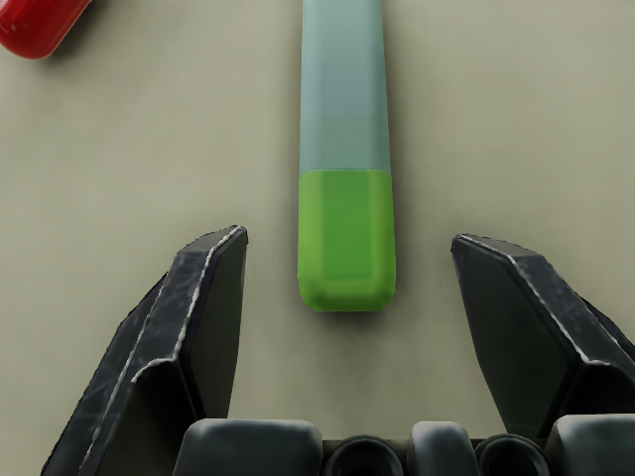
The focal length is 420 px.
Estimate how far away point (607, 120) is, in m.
0.136
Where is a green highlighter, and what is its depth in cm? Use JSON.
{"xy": [341, 55], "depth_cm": 12.4}
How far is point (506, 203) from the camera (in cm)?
13.0
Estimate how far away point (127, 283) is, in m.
0.124
